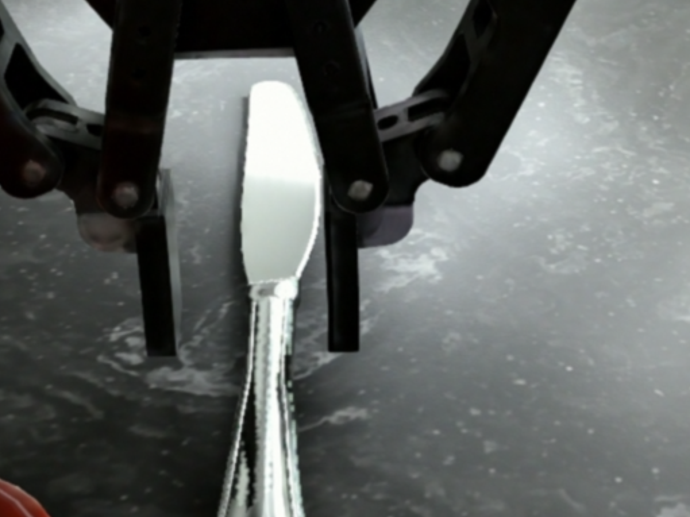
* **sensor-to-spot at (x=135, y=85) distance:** 26.7 cm
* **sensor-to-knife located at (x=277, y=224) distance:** 36.8 cm
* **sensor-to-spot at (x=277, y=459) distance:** 28.6 cm
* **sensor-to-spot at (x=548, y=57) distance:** 46.1 cm
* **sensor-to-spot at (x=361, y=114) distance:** 27.6 cm
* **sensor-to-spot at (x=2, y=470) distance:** 29.8 cm
